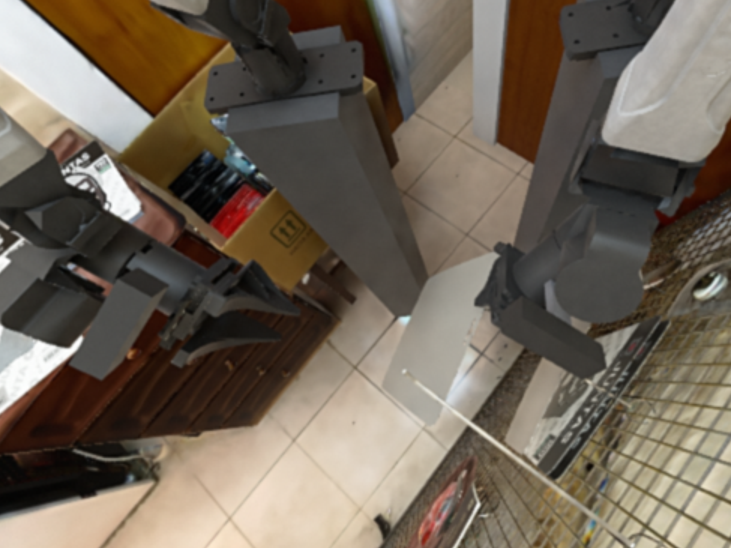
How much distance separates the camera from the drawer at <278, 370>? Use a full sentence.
From where the picture was taken, the drawer at <278, 370> is about 1290 mm away.
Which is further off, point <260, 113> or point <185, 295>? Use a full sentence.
Looking at point <260, 113> and point <185, 295>, the one further back is point <260, 113>.
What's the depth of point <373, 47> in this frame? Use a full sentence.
The image puts point <373, 47> at a depth of 1327 mm.
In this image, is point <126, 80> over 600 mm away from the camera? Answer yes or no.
Yes
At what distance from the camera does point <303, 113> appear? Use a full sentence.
Point <303, 113> appears at a camera distance of 460 mm.
